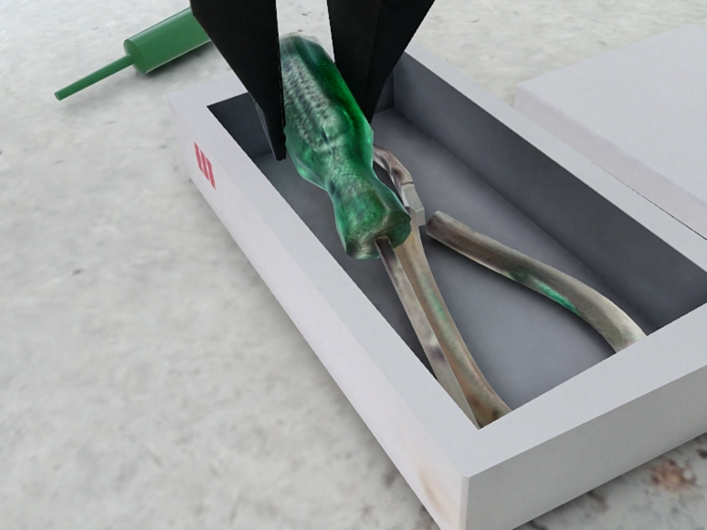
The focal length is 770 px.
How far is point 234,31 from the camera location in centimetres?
19.6

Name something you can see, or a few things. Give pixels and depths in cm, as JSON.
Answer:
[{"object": "pliers", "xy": [574, 292], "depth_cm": 22.1}, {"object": "small green handled screwdriver", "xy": [321, 108], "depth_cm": 23.1}]

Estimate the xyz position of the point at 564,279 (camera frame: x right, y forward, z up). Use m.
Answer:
(0.061, 0.224, -0.004)

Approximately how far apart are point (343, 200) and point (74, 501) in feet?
0.350

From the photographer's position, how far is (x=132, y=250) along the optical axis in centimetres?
26.7

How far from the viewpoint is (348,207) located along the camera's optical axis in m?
0.215

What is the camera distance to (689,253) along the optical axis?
7.87 inches

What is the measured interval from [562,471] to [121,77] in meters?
0.273

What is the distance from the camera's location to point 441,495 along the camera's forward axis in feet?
0.573

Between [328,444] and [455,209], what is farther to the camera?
[455,209]

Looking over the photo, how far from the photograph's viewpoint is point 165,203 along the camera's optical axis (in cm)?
28.5

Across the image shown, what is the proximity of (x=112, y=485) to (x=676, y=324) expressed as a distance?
0.482 feet

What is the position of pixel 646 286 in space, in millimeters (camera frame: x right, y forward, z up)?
(82, 218, -6)

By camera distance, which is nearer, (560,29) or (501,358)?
(501,358)

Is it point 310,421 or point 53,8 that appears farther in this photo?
point 53,8

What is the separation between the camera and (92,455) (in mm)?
208

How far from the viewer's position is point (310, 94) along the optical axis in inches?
9.27

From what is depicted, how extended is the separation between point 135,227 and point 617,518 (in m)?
0.184
